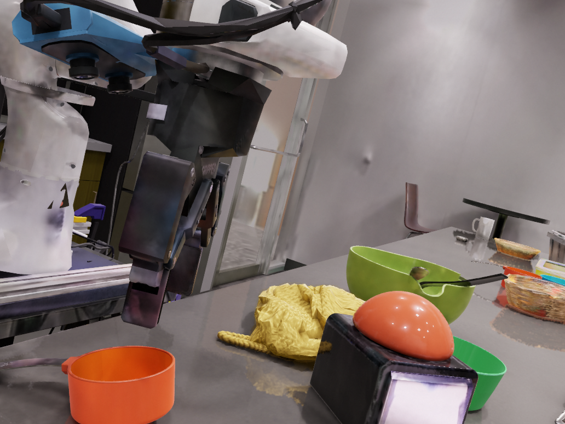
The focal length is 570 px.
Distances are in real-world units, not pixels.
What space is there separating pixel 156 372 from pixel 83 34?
0.830 ft

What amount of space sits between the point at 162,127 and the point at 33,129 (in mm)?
504

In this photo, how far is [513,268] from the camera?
1488 millimetres

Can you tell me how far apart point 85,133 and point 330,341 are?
50.2cm

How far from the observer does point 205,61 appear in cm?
34.4

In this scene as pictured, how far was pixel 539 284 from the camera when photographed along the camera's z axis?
1.34 m

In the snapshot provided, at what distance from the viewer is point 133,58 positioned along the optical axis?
14.60 inches

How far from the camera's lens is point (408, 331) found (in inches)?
18.40

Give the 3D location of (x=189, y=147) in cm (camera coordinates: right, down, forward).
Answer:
(-5.6, -3.9, 34.3)

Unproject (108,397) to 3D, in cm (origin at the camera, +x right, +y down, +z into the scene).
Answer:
(-11.3, 12.0, 36.7)

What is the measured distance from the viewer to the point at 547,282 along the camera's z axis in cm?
134.2

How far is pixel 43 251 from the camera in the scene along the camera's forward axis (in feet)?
2.64

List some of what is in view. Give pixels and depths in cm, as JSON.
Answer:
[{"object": "wicker basket", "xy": [519, 293], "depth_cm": 117.4}, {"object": "black box", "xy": [388, 360], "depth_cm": 44.7}]

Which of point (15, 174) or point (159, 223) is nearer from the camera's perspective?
point (159, 223)

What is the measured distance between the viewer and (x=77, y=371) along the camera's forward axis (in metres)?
0.41

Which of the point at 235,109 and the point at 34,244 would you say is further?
the point at 34,244

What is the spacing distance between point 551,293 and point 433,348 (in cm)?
100.1

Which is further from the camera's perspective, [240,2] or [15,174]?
[15,174]
